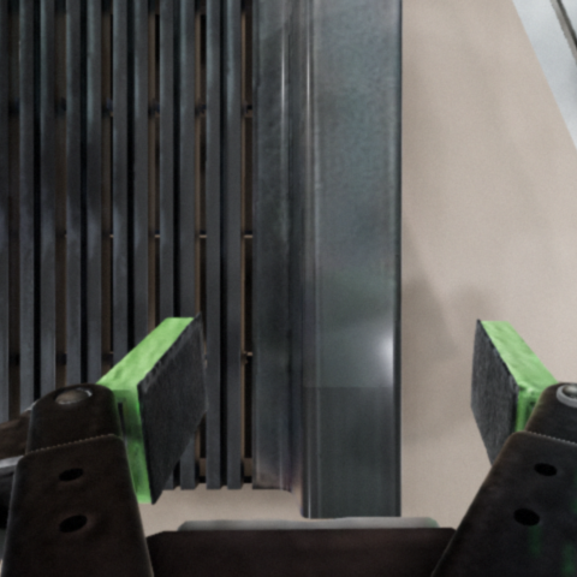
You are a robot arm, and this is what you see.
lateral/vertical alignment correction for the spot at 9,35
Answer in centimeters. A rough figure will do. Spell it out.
Eleven centimetres to the left, eight centimetres up.
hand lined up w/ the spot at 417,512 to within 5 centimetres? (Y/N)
N.
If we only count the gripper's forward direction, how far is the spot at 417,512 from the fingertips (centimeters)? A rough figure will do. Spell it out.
Six centimetres.
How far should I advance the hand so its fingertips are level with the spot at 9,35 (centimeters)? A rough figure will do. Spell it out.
Eight centimetres.
